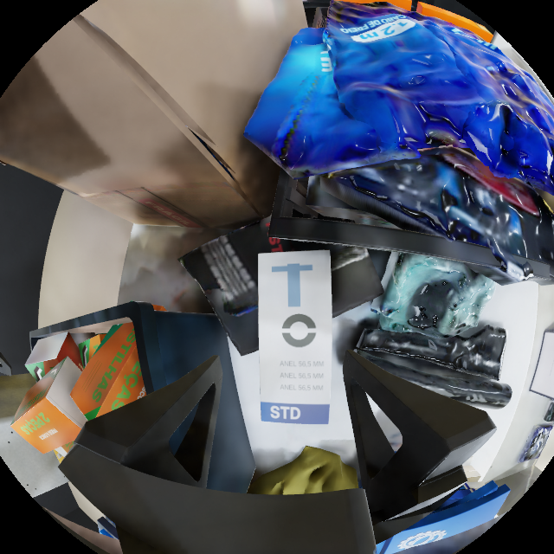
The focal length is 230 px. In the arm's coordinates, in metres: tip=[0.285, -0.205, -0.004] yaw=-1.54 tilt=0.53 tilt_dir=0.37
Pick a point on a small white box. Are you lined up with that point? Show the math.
Small white box: pixel (293, 287)
Going straight down, the gripper lands at: (292, 350)
Error right in the image ~ 0.002 m
Error up in the image ~ 0.041 m
Image right, in the arm's axes = (cos(yaw), sin(yaw)) = (cos(-1.54), sin(-1.54)) = (0.031, -1.000)
Image up, in the arm's axes = (-sin(yaw), cos(yaw)) = (1.000, 0.031)
Move = error right * image right + error up * image up = 0.002 * (0.031, -1.000) + 0.041 * (1.000, 0.031) = (0.041, -0.001) m
Goal = tip + move = (0.285, -0.205) + (0.041, -0.001) = (0.326, -0.206) m
Distance to move = sqrt(0.041**2 + (-0.001)**2) = 0.041 m
Lined up (within 0.02 m)? 0.041 >= 0.02, so no
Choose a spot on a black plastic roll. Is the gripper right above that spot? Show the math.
Black plastic roll: pixel (473, 361)
Going straight down, the gripper lands at: (292, 350)
Error right in the image ~ 0.181 m
Error up in the image ~ -0.038 m
Image right, in the arm's axes = (cos(yaw), sin(yaw)) = (cos(-1.54), sin(-1.54)) = (0.031, -1.000)
Image up, in the arm's axes = (-sin(yaw), cos(yaw)) = (1.000, 0.031)
Move = error right * image right + error up * image up = 0.181 * (0.031, -1.000) + (-0.038) * (1.000, 0.031) = (-0.032, -0.182) m
Goal = tip + move = (0.285, -0.205) + (-0.032, -0.182) = (0.253, -0.387) m
Distance to move = sqrt((-0.032)**2 + (-0.182)**2) = 0.185 m
Lined up (within 0.02 m)? 0.185 >= 0.02, so no
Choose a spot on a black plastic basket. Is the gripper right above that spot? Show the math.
Black plastic basket: pixel (304, 228)
Going straight down, the gripper lands at: (292, 350)
Error right in the image ~ 0.013 m
Error up in the image ~ 0.069 m
Image right, in the arm's axes = (cos(yaw), sin(yaw)) = (cos(-1.54), sin(-1.54)) = (0.031, -1.000)
Image up, in the arm's axes = (-sin(yaw), cos(yaw)) = (1.000, 0.031)
Move = error right * image right + error up * image up = 0.013 * (0.031, -1.000) + 0.069 * (1.000, 0.031) = (0.069, -0.011) m
Goal = tip + move = (0.285, -0.205) + (0.069, -0.011) = (0.354, -0.216) m
Distance to move = sqrt(0.069**2 + (-0.011)**2) = 0.070 m
Lined up (within 0.02 m)? 0.070 >= 0.02, so no
